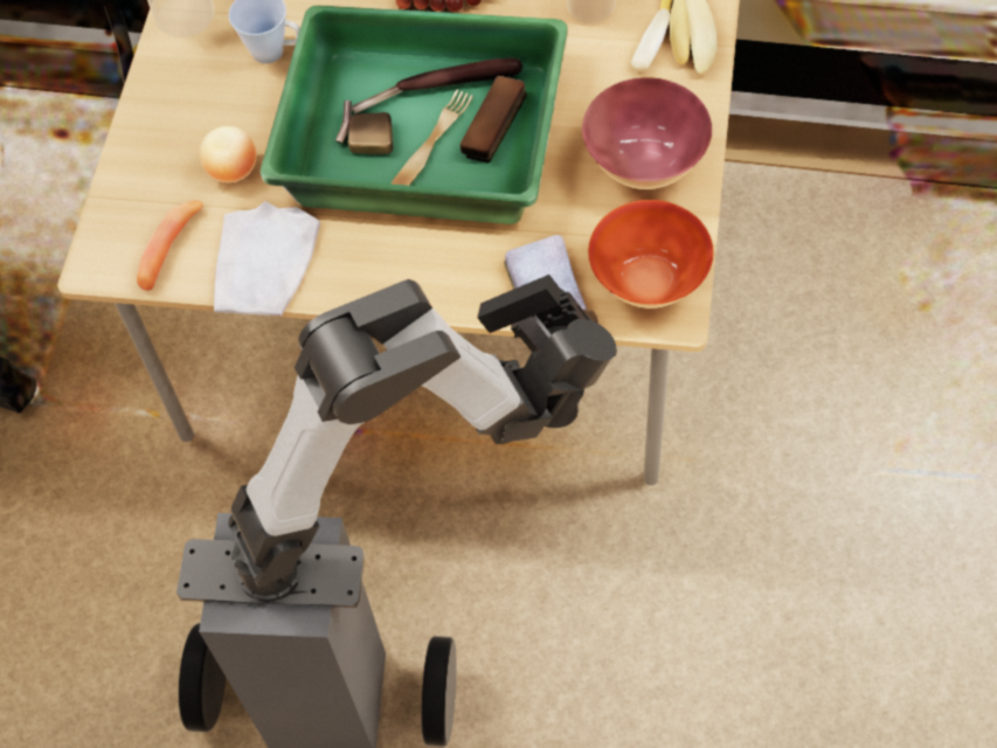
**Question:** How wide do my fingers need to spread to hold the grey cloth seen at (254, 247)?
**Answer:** 0.11 m

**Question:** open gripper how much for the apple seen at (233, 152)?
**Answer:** About 0.07 m.

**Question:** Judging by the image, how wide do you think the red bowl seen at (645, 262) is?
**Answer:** I'd put it at 0.13 m.

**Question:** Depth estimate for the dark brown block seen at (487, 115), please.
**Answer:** The depth is 2.06 m.

